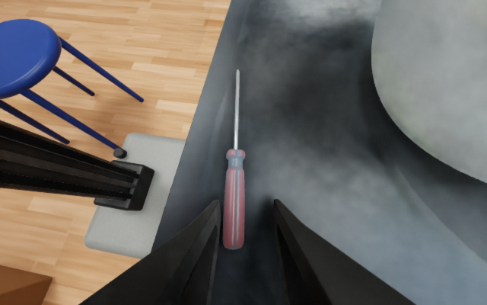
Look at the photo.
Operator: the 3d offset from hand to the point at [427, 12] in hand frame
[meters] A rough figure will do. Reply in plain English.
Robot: 0.08 m to the right, 0.10 m up and 0.02 m forward, relative to the hand.
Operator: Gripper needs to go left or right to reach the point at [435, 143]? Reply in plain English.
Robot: For the point at [435, 143], it's right.
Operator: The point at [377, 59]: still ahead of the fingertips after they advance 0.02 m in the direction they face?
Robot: yes
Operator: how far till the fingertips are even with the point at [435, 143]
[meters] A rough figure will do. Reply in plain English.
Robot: 0.01 m ahead.
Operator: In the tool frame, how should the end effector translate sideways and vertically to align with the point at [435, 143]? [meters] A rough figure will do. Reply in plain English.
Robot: The sideways and vertical offset from the gripper's axis to the point at [435, 143] is 0.11 m to the right and 0.04 m up.
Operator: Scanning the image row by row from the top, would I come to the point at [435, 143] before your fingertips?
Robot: Yes.
